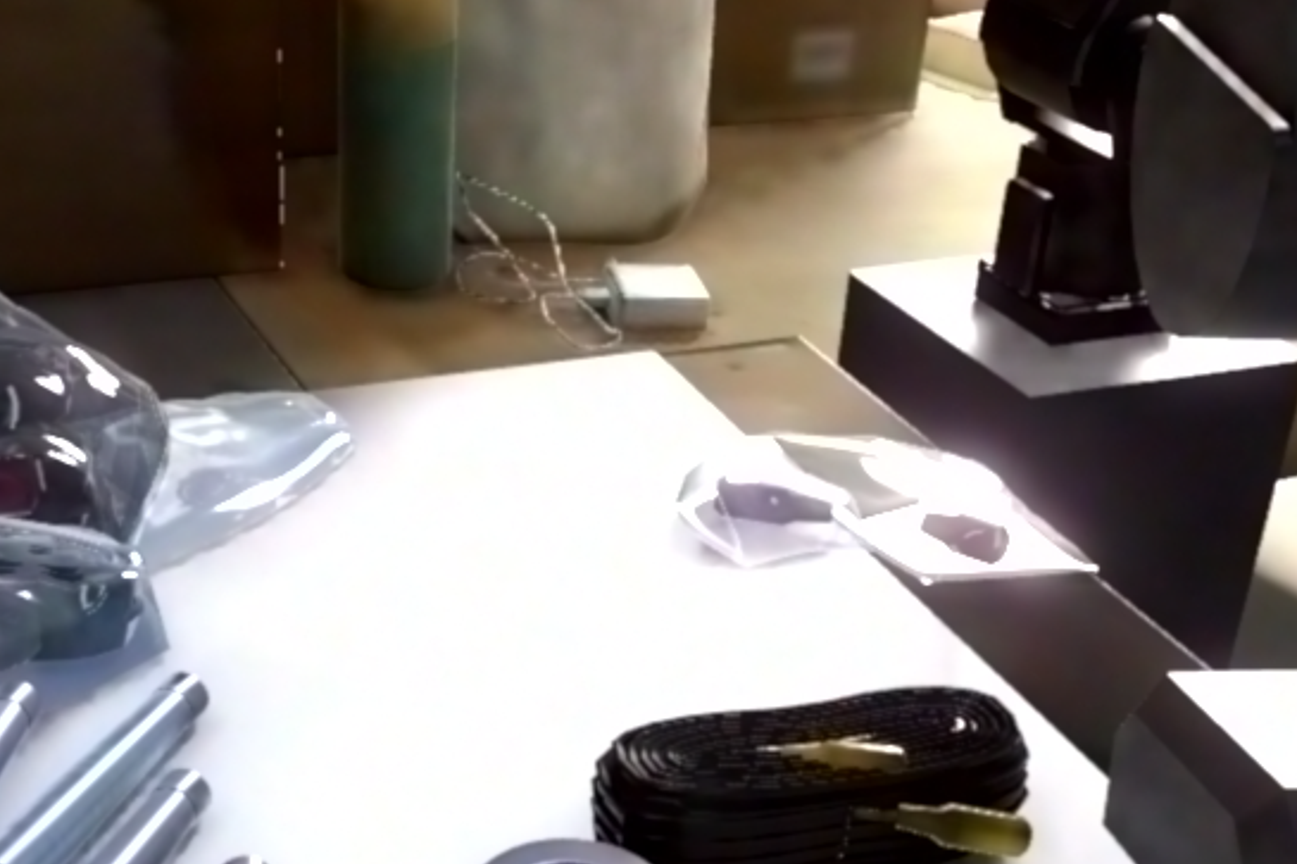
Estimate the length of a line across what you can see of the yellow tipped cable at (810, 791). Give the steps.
Real size ≈ 11.5 cm
Edge pixels: (592, 820), (1027, 763)
Size in the image = √((1027 - 592)² + (820 - 763)²) = 439 px
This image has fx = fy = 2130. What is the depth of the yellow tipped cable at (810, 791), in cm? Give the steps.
Depth = focal length × real size / size in the image = 2130 × 11.5 / 439 = 55.8 cm
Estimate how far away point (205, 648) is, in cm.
63.1
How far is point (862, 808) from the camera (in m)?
0.537
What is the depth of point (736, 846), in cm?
53.0
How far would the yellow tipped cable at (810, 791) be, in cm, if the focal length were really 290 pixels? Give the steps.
Depth = focal length × real size / size in the image = 290 × 11.5 / 439 = 7.6 cm
